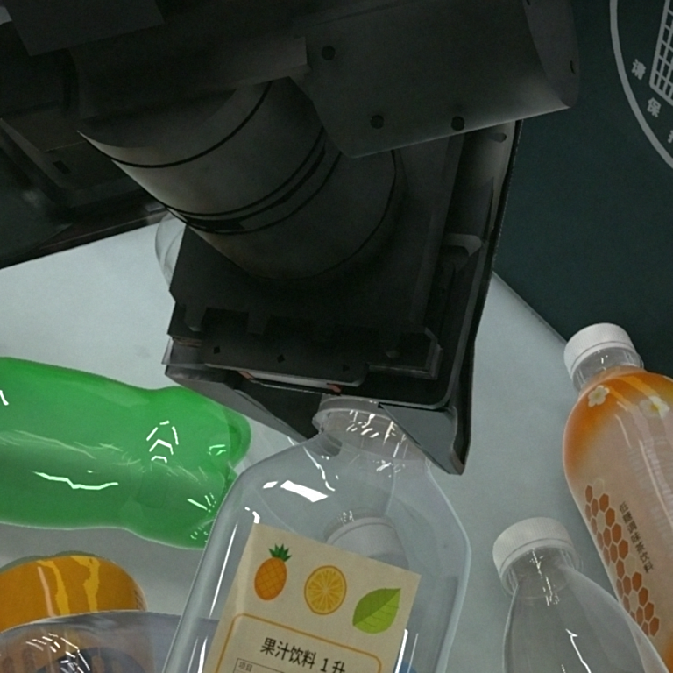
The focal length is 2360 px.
Okay, how far behind the spot at pixel (180, 338) does the spot at pixel (609, 17) sit?
A. 13.1in
B. 23.4in
C. 4.1in
D. 7.3in
-> A
how far away is the spot at pixel (407, 208) from the camera in this shot
A. 47.9in
B. 13.6in
C. 25.5in
-> C
Work out how far the spot at pixel (547, 244) is from the camera's viewpoint.
A. 23.0in
B. 42.7in
C. 79.3in
D. 147.4in
-> B
Let me know the depth of the spot at pixel (7, 47).
A. 46.8in
B. 16.0in
C. 22.9in
D. 32.7in
-> C
Guess how far the spot at pixel (485, 289) is from the lens.
A. 6.7in
B. 3.3in
C. 13.5in
D. 27.4in
-> D
Need depth of the spot at pixel (609, 274) from the camera.
A. 41.6in
B. 88.8in
C. 19.5in
D. 189.4in
-> A
I want to know how far the spot at pixel (609, 274) is from the spot at pixel (485, 289).
A. 14.5in
B. 29.7in
C. 7.1in
D. 60.9in
-> A
